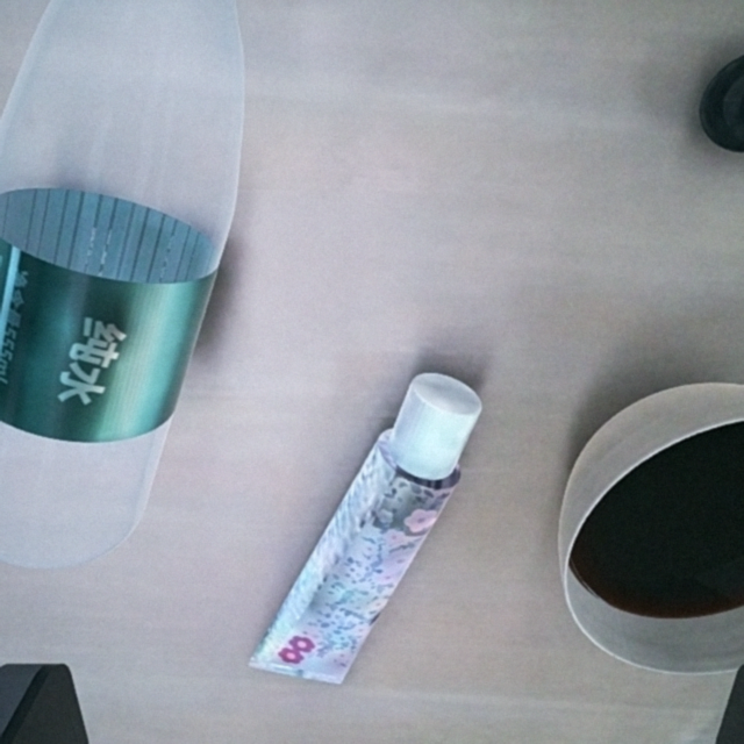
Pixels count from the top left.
Query: What's the distance from my viewpoint to the floral toothpaste tube seen at (383, 551) in centimetres? Number only.
Result: 26.0
Query: What's the distance from my viewpoint to pixel (330, 395) in centimetres? Number only.
Result: 26.0
Query: What's the distance from my viewpoint to pixel (178, 502) in centimetres? Number only.
Result: 28.4
Query: What's the distance from my viewpoint to pixel (463, 128) in centimetres? Number only.
Result: 21.4
Query: Horizontal alignment with pixel (330, 395) requires moving which way, left or right?
Result: left
Query: How far above or below the gripper's pointing line does pixel (463, 128) sit in the in-hand camera in centimetres? Number only. Positive means down.
Result: -5.9
Query: Which direction, left or right, aligns the end effector with pixel (463, 128)?
Result: right
Query: Lateral shift needed to align the end effector with pixel (178, 502) in centimetres? Number only. Use signs: + is right.
Result: -8.6
